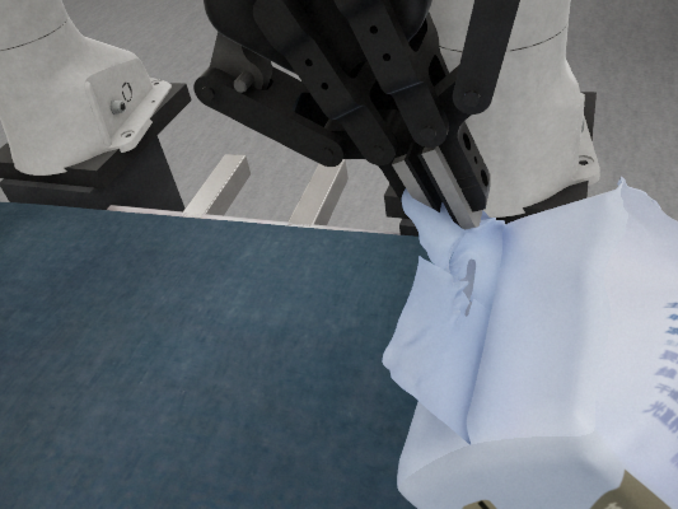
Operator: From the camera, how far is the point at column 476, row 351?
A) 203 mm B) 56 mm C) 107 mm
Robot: A
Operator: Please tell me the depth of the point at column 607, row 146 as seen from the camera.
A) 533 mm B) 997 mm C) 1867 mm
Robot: C
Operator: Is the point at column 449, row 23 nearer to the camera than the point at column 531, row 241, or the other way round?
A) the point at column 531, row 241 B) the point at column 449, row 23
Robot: A
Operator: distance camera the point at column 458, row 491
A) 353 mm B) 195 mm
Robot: B
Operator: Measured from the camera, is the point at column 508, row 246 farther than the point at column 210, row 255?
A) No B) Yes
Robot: A
